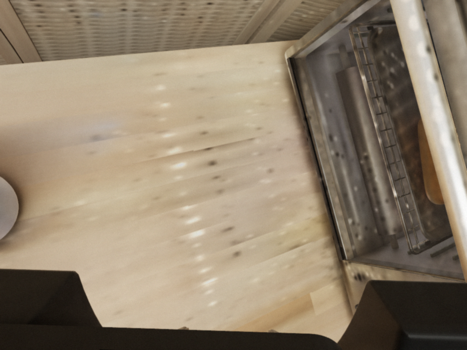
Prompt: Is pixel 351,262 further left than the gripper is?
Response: No.

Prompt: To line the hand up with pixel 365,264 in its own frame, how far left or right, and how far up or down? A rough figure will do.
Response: 6 in to the right and 4 in down.

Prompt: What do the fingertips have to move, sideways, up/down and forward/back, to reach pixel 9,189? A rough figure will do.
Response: 9 in to the left, 0 in up and 6 in forward.

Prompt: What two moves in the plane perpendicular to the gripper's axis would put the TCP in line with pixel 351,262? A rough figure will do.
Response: 6 in to the right and 5 in down.

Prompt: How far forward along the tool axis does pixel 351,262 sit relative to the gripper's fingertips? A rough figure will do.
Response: About 9 in.

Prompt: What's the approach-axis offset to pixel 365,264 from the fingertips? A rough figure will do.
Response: About 8 in.

